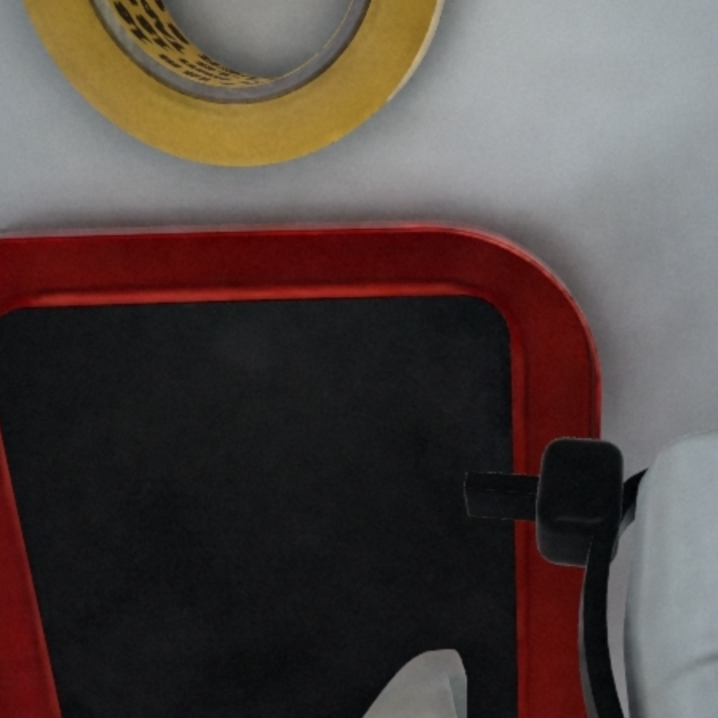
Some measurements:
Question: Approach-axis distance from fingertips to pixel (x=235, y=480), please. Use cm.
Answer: 2.0 cm.

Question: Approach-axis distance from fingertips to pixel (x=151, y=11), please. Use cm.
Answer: 1.7 cm.

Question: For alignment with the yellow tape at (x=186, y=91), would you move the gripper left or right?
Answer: Left.

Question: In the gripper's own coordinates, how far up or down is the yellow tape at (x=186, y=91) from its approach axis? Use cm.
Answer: 6.6 cm up.

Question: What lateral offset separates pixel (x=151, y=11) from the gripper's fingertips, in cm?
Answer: 4.8 cm left.

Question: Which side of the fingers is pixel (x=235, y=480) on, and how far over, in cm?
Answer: 4.5 cm left.

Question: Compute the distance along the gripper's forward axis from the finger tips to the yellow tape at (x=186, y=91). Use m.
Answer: 0.005 m.

